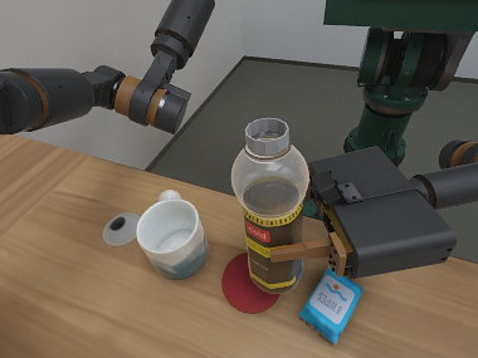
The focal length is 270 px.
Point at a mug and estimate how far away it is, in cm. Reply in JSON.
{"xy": [177, 250], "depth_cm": 36.0}
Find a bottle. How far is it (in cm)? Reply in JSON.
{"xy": [271, 206], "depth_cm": 22.8}
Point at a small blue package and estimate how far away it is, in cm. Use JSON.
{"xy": [331, 315], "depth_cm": 35.5}
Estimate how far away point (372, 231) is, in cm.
25.1
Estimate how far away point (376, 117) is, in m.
0.60
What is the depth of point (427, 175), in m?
0.30
